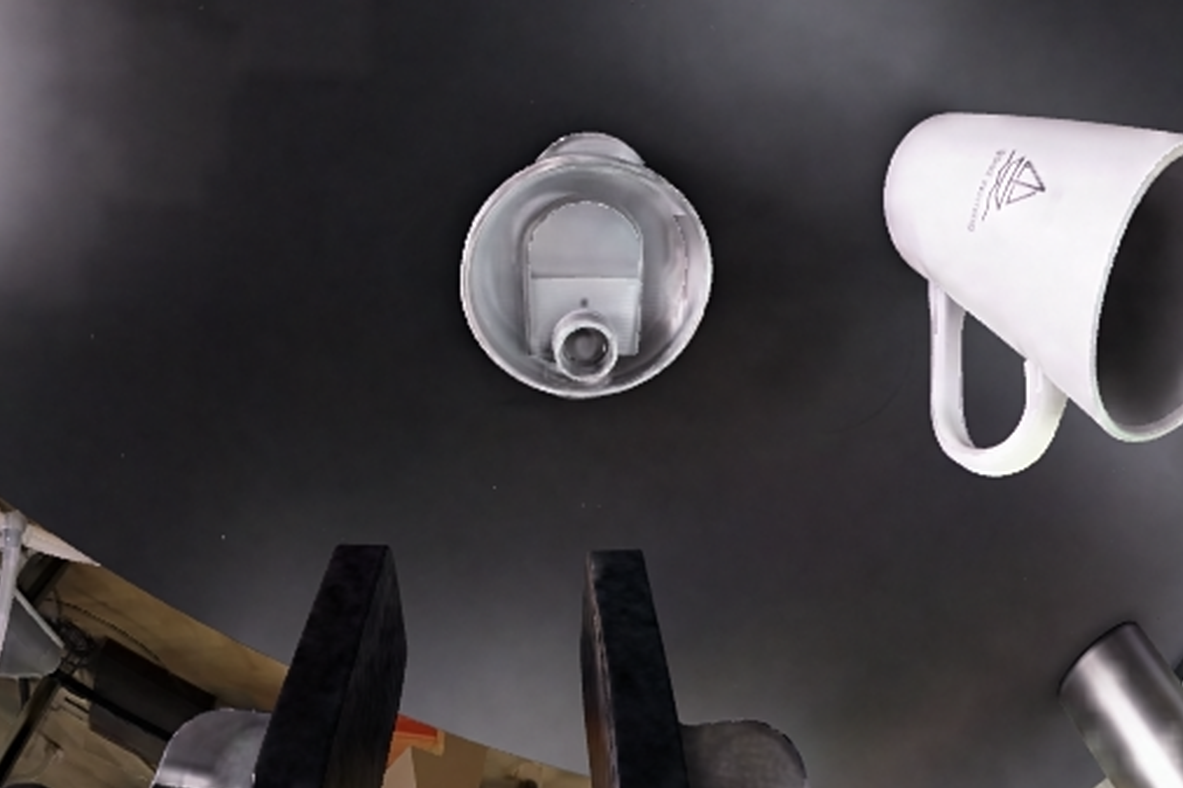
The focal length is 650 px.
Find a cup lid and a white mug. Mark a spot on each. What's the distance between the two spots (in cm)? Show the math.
Cup lid: pixel (623, 274), depth ≈ 22.5 cm
White mug: pixel (1167, 267), depth ≈ 13.4 cm
Gap across the image ≈ 17.3 cm
Depth gap = 22.5 - 13.4 = 9.1 cm
Total distance = √(gap across the image² + depth gap²) = √(17.3² + 9.1²) = 19.5 cm
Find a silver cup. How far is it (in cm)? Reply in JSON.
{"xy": [1125, 665], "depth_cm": 30.9}
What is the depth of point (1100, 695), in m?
0.32
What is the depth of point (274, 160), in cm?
21.8
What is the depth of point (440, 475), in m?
0.28
